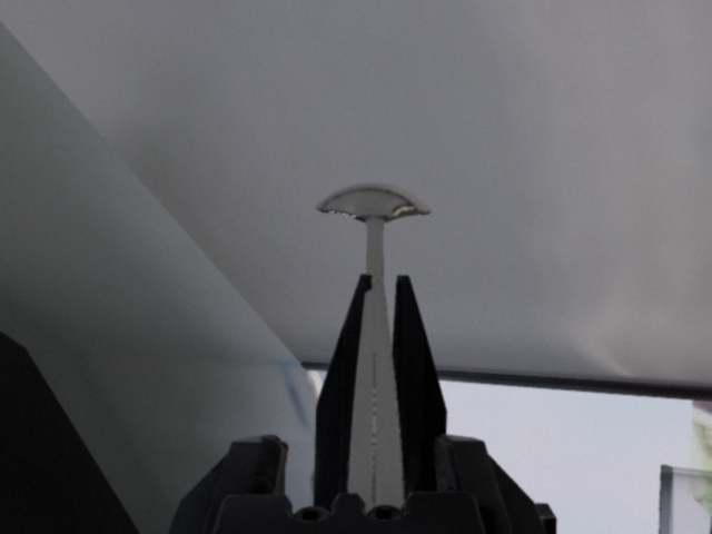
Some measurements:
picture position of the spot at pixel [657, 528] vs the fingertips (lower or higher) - Lower.
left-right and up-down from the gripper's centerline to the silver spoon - 0.3 centimetres to the right, 0.5 centimetres up.
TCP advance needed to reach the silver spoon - 1.9 centimetres.
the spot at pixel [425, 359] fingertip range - 5.4 centimetres.
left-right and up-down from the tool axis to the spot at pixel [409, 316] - 1.5 centimetres to the right, 1.2 centimetres up.
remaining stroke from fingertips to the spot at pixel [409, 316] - 5.3 centimetres.
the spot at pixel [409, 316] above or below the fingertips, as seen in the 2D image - Above.
